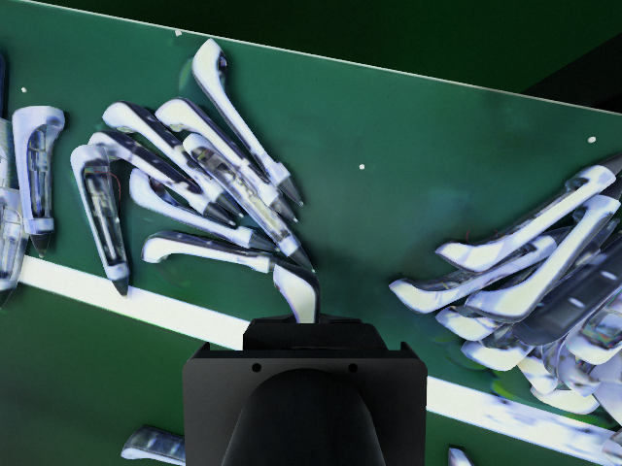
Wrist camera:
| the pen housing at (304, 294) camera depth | 16.1 cm |
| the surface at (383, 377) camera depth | 8.9 cm |
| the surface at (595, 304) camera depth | 17.3 cm |
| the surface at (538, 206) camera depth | 20.8 cm |
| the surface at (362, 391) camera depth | 8.9 cm |
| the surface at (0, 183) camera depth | 26.2 cm |
